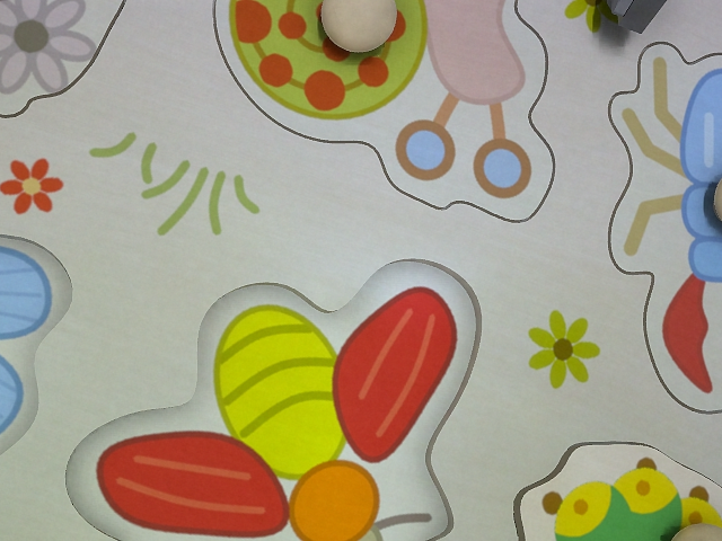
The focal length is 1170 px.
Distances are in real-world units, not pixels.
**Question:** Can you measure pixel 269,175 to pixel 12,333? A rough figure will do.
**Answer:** 2in

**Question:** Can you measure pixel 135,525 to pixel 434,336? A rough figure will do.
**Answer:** 2in

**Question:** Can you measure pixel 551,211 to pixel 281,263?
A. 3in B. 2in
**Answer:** B.

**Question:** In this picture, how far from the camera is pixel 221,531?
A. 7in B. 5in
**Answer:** A.

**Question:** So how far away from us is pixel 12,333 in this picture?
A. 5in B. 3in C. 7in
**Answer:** C.

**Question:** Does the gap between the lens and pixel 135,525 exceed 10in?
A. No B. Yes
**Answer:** A.

